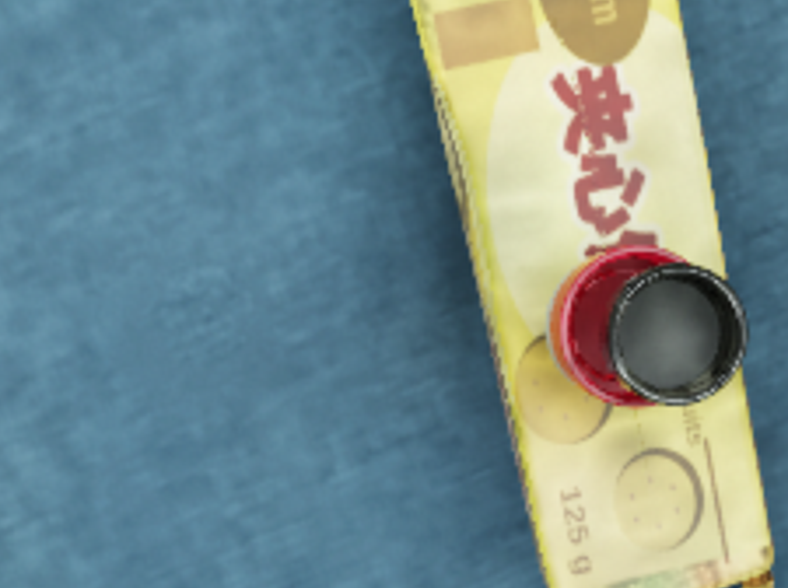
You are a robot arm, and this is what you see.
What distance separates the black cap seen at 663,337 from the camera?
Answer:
Approx. 238 mm
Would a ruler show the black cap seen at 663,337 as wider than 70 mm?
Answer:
Nope
